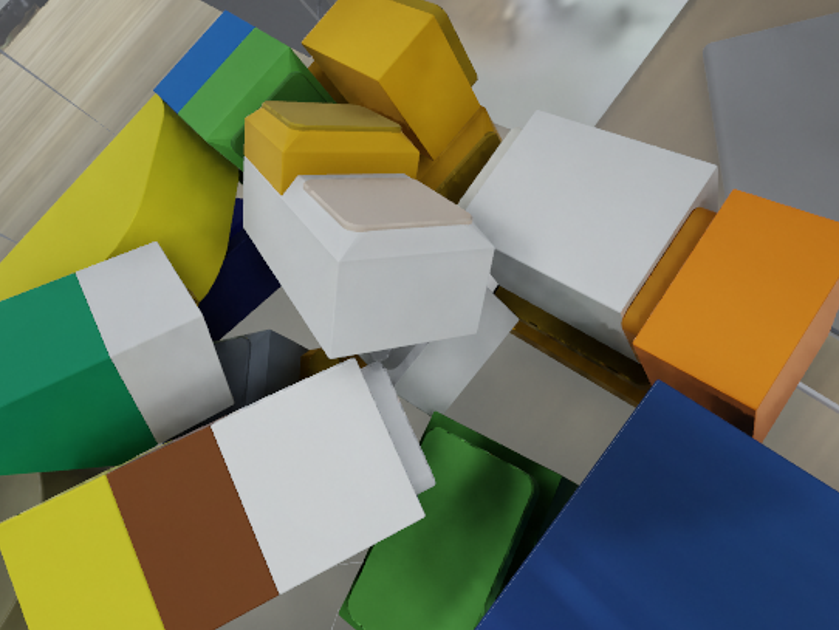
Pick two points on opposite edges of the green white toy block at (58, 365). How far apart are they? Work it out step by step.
Actual size ≈ 4.2 cm
Endpoints: (29, 289), (98, 467)
Apparent size = √((98 - 29)² + (467 - 289)²) = 191 px
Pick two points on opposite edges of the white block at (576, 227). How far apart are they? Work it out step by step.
Actual size ≈ 4.2 cm
Endpoints: (536, 306), (624, 136)
Apparent size = √((624 - 536)² + (306 - 136)²) = 191 px
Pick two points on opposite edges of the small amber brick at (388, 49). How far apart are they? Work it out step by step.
Actual size ≈ 4.4 cm
Endpoints: (334, 3), (470, 118)
Apparent size = √((470 - 334)² + (118 - 3)²) = 178 px
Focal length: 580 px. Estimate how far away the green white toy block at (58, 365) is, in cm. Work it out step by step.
Depth = focal length · actual size / apparent size = 580 · 4.2 / 191 = 12.8 cm
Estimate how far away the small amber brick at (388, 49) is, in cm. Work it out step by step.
Depth = focal length · actual size / apparent size = 580 · 4.4 / 178 = 14.3 cm
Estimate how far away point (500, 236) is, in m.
0.115
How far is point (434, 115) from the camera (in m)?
0.141
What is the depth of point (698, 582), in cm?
7.5
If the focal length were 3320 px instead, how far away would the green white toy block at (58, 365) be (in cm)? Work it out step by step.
Depth = focal length · actual size / apparent size = 3320 · 4.2 / 191 = 73.0 cm
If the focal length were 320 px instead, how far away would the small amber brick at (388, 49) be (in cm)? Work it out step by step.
Depth = focal length · actual size / apparent size = 320 · 4.4 / 178 = 7.9 cm
